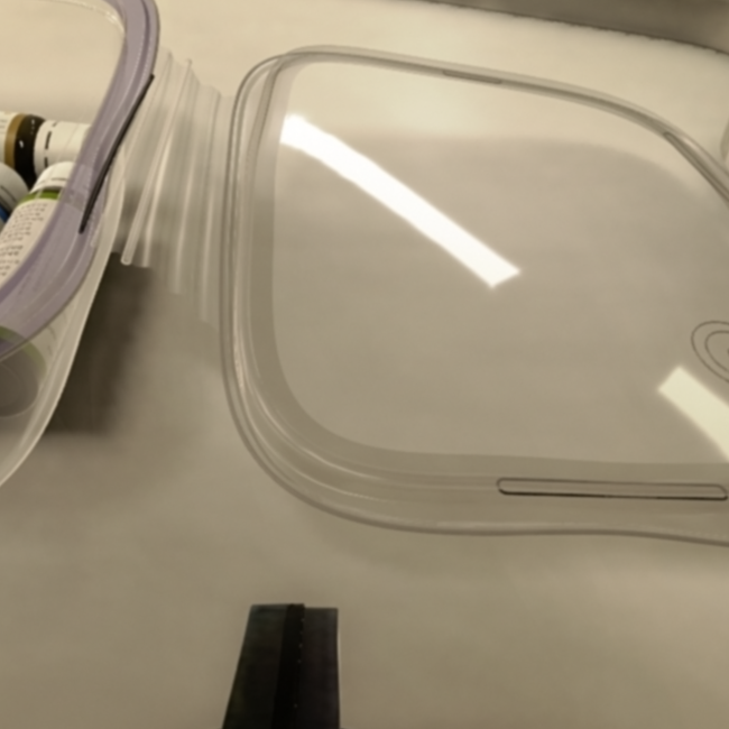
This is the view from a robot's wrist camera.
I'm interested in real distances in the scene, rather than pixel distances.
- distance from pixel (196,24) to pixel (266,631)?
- 323 millimetres
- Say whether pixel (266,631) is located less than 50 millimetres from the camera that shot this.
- nope
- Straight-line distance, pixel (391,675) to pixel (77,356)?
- roughly 112 millimetres
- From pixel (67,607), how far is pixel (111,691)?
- Estimated: 20 millimetres.
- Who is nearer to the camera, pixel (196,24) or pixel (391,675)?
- Pretty sure it's pixel (391,675).
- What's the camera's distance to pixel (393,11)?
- It's roughly 378 millimetres from the lens.
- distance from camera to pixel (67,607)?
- Its depth is about 156 millimetres.
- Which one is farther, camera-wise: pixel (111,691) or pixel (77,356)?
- Pixel (77,356) is deeper.
